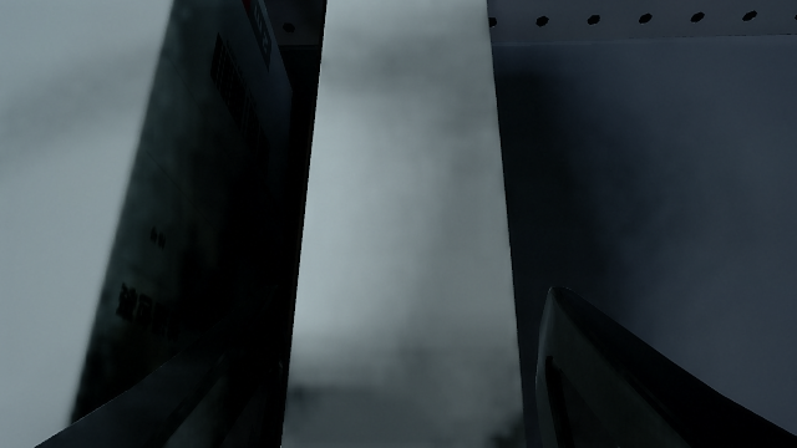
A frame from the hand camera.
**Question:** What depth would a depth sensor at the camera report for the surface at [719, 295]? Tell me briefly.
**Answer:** I'd say 166 mm.

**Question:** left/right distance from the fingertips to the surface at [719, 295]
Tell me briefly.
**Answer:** Around 110 mm to the right.

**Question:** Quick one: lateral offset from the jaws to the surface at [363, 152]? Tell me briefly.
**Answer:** 8 mm to the left, approximately.

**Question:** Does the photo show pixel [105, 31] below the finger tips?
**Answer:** No.

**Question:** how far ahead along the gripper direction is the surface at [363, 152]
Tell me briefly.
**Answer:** The surface at [363, 152]: 7 mm.

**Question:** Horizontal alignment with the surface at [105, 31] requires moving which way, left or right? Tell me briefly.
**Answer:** Looks like left.

